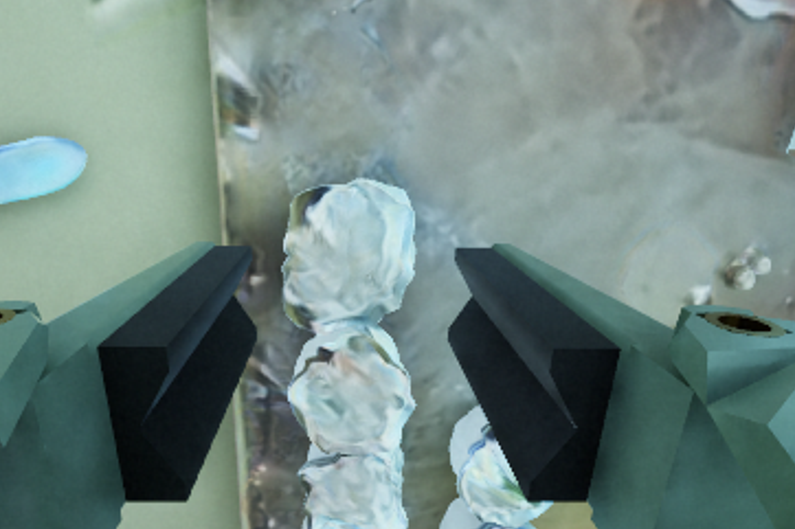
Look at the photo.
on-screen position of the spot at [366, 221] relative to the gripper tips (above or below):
above
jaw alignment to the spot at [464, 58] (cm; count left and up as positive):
[-3, +5]
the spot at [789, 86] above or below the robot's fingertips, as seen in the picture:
above
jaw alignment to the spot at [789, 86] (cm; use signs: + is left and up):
[-12, +4]
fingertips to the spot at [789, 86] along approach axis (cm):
4
